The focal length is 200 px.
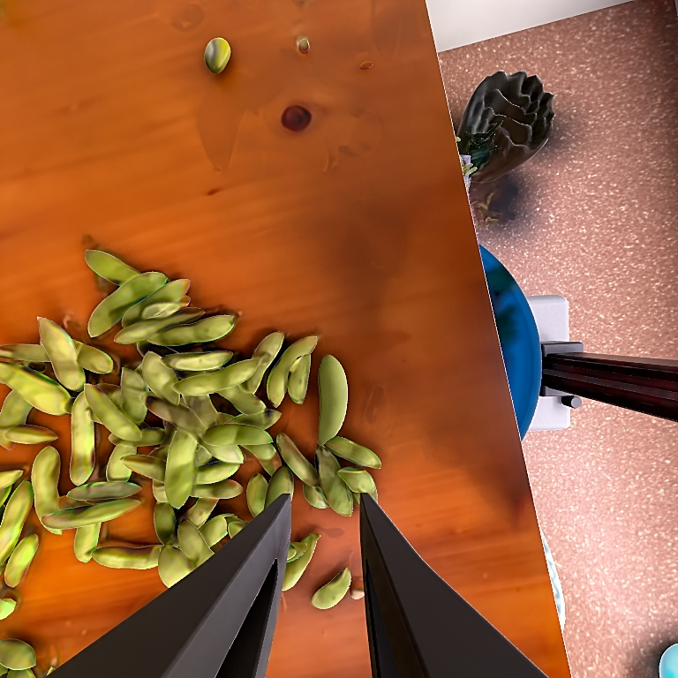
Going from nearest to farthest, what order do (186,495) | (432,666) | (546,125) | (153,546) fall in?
(432,666), (186,495), (153,546), (546,125)

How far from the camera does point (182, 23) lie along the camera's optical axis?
4.38 inches

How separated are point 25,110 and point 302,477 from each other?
0.255 m

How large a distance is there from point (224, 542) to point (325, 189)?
21.1cm

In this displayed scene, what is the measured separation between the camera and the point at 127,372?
10.3 centimetres

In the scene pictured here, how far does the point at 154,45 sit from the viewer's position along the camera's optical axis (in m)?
0.112

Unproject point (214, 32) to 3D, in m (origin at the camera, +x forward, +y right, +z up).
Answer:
(0.111, -0.068, 0.167)

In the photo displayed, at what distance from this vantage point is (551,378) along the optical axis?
1.929ft

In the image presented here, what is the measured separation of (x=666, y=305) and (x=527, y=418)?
4.232 feet

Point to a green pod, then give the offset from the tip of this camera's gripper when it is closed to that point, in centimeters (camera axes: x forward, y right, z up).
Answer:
(335, 392), offset (4.0, 0.2, 2.8)

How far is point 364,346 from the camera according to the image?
11.6 centimetres

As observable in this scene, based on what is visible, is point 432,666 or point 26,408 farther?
point 26,408

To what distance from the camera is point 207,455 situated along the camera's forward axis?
0.366ft

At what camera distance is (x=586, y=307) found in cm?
86.2

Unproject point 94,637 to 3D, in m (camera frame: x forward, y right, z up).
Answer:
(0.123, -0.148, -0.180)

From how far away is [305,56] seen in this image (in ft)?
0.364

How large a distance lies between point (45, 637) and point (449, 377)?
28.9 cm

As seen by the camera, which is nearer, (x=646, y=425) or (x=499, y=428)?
(x=499, y=428)
